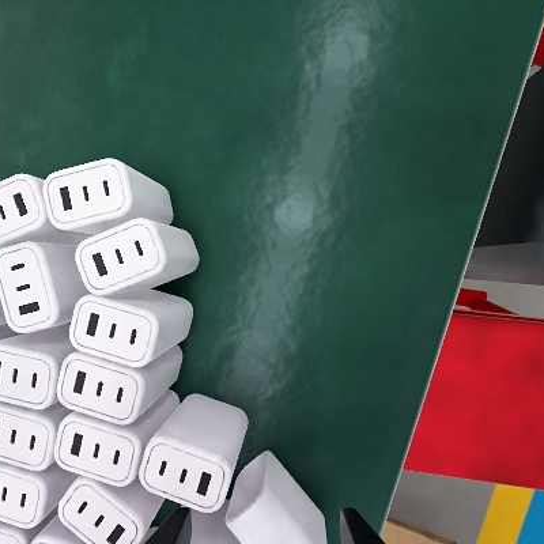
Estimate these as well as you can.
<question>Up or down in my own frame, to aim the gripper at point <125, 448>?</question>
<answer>Down.</answer>
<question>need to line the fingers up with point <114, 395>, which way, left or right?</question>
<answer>Left.</answer>
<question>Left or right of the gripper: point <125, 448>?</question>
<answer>Left.</answer>
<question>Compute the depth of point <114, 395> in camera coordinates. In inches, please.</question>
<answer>Roughly 5.9 inches.</answer>
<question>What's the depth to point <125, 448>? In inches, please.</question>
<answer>Roughly 5.9 inches.</answer>
